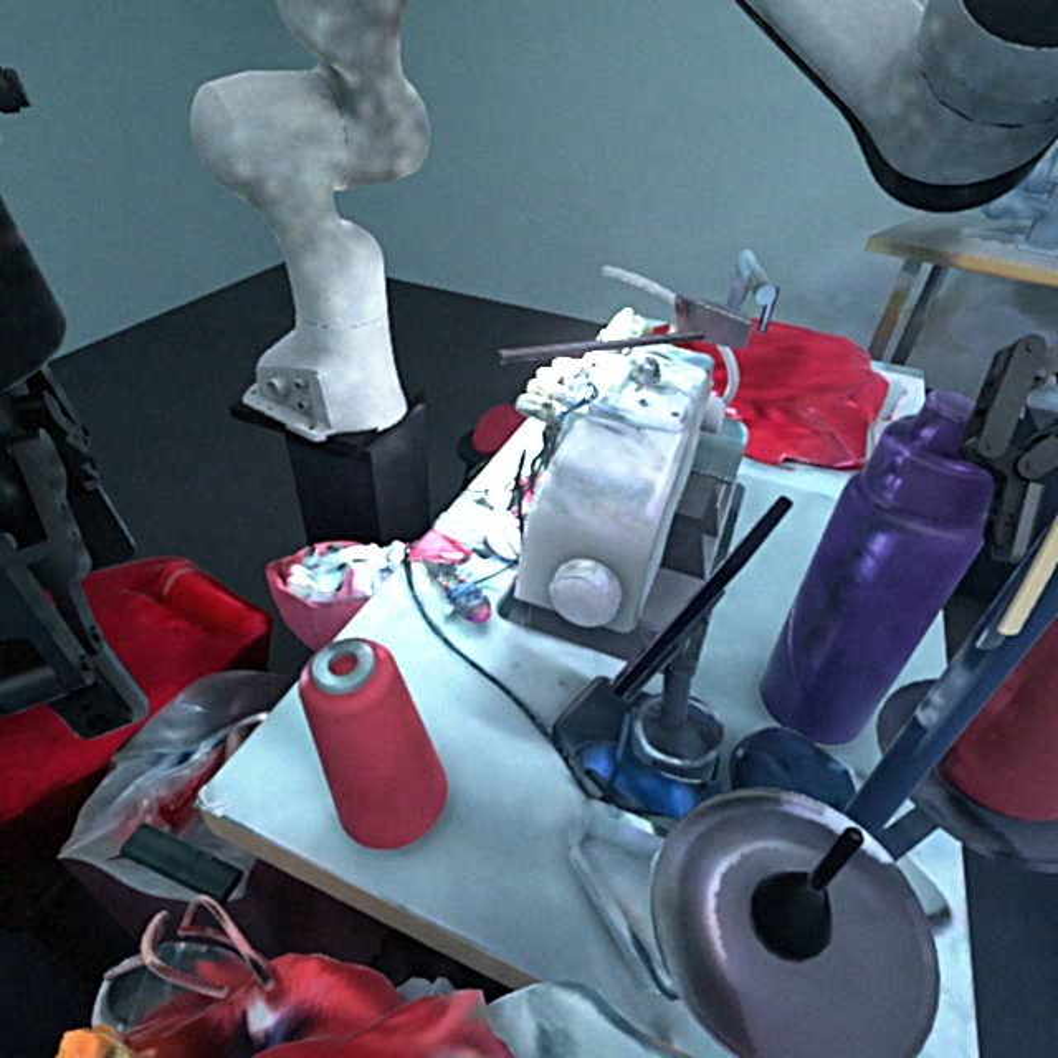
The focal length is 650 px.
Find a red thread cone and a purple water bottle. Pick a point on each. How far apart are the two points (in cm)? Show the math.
Red thread cone: pixel (386, 786), depth ≈ 40.9 cm
Purple water bottle: pixel (824, 662), depth ≈ 49.6 cm
Gap in the image plane ≈ 32.0 cm
Depth gap = 49.6 - 40.9 = 8.7 cm
Straight-line distance = √(gap in the image plane² + depth gap²) = √(32.0² + 8.7²) = 33.2 cm
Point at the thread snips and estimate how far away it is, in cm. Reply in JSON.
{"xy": [478, 607], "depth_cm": 62.2}
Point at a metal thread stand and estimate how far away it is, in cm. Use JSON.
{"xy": [797, 919], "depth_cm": 25.6}
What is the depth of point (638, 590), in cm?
57.1
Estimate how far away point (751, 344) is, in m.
1.095
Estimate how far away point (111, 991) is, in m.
0.400
